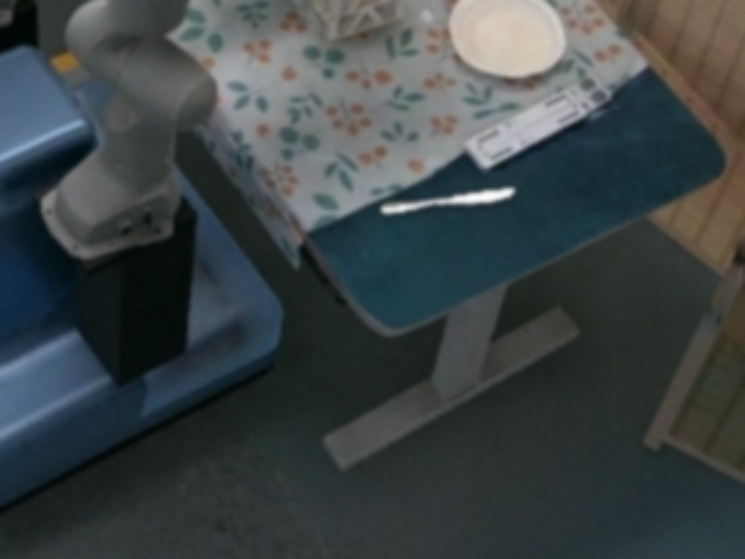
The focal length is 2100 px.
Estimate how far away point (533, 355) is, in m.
4.13
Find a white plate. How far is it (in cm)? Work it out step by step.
Pixel: (504, 32)
Endpoints: (450, 31), (563, 31)
Size in the image = 563 − 450 = 113 px
True size ≈ 20.1 cm
Distance from the camera = focal length × true size / size in the image = 2100 × 20.1 / 113 = 373.5 cm
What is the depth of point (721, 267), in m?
4.25
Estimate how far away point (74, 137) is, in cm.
339.7
